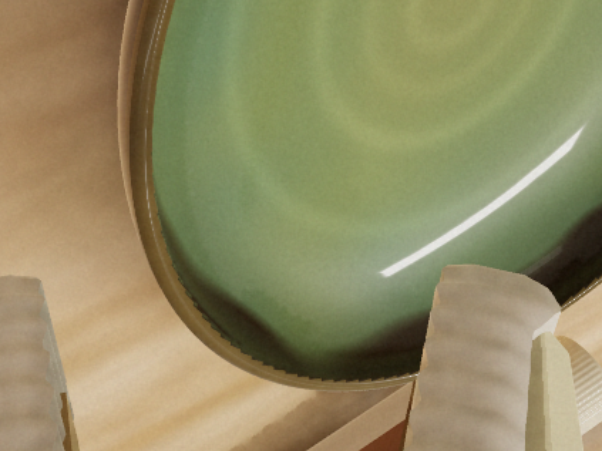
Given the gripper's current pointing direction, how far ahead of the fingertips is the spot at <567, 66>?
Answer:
13.0 centimetres
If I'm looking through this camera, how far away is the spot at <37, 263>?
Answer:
22.2 centimetres
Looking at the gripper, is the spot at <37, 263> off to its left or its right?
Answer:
Left
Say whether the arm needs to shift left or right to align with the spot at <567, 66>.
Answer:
Right
